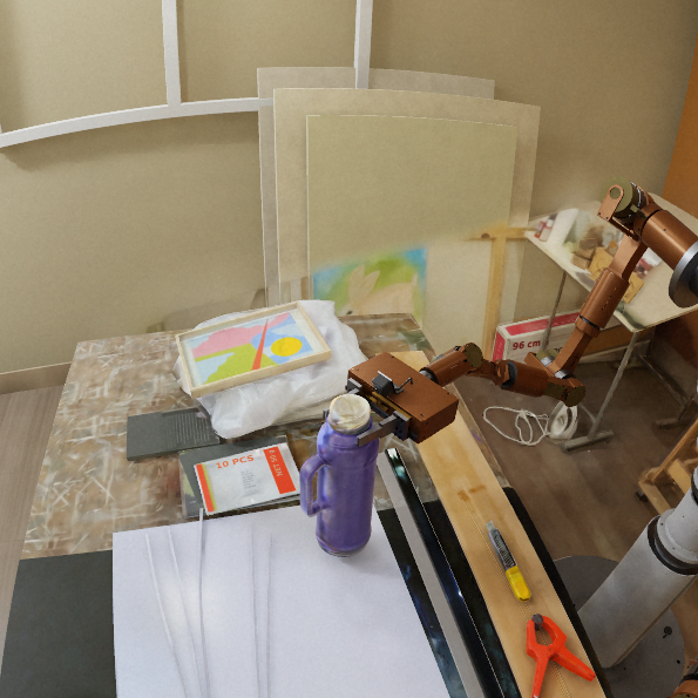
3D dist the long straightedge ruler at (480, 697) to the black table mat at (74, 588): 71.5 centimeters
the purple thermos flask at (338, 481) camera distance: 76.0 centimeters
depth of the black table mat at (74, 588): 78.7 centimeters
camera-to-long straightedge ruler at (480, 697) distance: 68.3 centimeters
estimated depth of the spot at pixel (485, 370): 95.6 centimeters
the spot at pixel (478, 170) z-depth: 219.9 centimeters
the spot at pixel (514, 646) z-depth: 75.7 centimeters
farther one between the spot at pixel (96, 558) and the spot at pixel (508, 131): the spot at pixel (508, 131)
